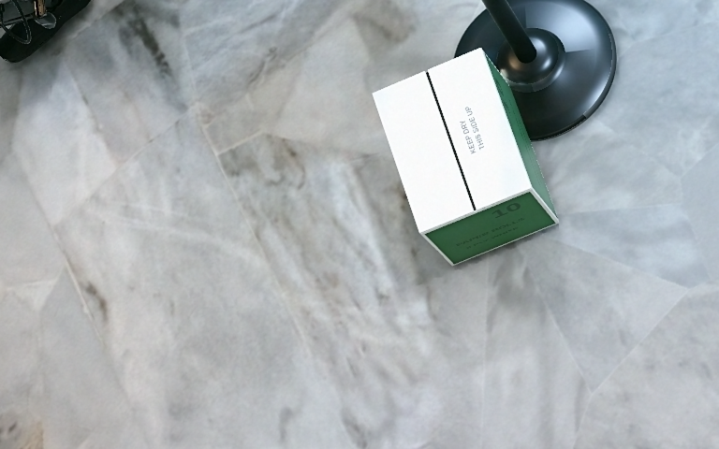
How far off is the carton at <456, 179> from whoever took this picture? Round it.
roughly 14 feet
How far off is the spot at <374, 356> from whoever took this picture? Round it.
roughly 15 feet
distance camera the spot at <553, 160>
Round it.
roughly 15 feet
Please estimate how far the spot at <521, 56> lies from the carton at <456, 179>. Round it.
roughly 1 foot
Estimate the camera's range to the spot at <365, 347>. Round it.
roughly 15 feet
